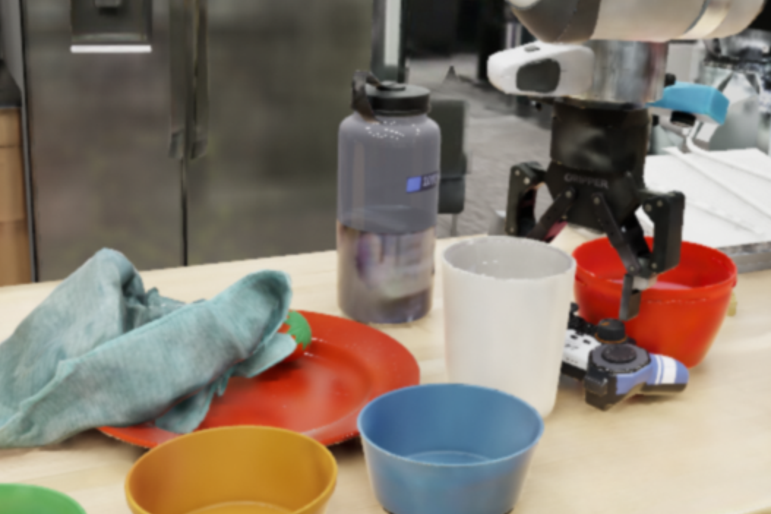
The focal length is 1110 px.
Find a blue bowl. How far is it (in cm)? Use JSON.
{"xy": [445, 478], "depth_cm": 65.4}
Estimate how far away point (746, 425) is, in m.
0.830
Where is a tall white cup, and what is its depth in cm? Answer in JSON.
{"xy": [530, 333], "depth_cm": 78.0}
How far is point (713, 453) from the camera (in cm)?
78.6
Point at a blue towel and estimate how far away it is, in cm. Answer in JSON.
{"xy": [69, 340], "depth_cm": 76.4}
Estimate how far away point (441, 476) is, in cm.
65.3
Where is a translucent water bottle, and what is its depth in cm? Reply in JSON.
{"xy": [384, 199], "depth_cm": 94.9}
